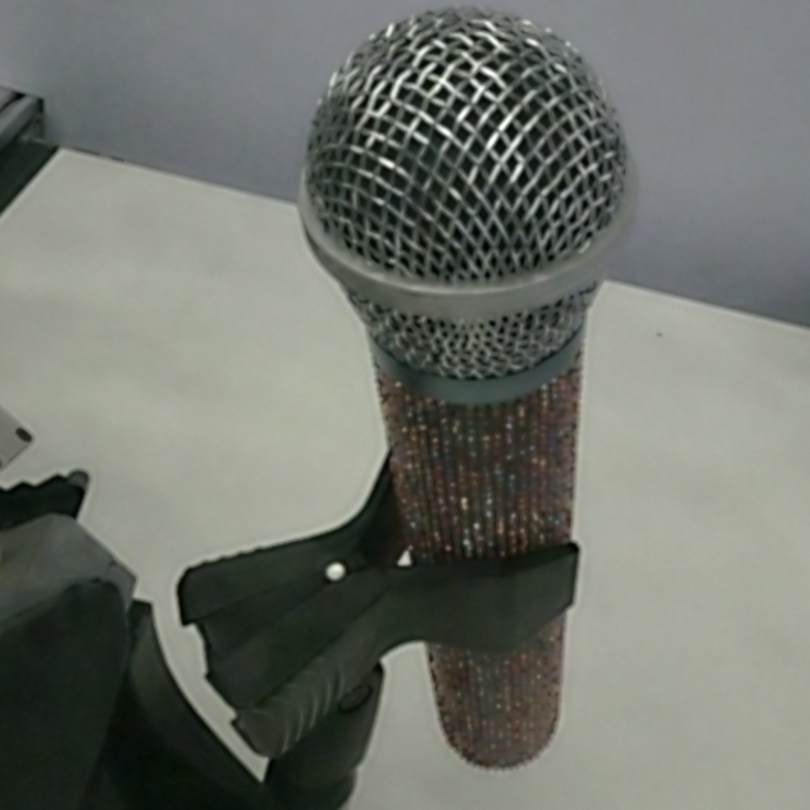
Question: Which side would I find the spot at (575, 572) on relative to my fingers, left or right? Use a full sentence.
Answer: To bring the tool in line with the spot at (575, 572), nudge it right.

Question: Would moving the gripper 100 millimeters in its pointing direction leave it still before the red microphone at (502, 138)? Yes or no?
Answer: No

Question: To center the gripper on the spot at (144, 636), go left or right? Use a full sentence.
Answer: To center on the spot at (144, 636), the arm must translate left.

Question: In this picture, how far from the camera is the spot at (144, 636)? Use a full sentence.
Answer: The estimated depth of the spot at (144, 636) from the camera is 248 millimeters.

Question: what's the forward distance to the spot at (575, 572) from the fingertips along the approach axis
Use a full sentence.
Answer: Along the tool axis, the spot at (575, 572) sits beyond the tool tip by 59 millimeters.

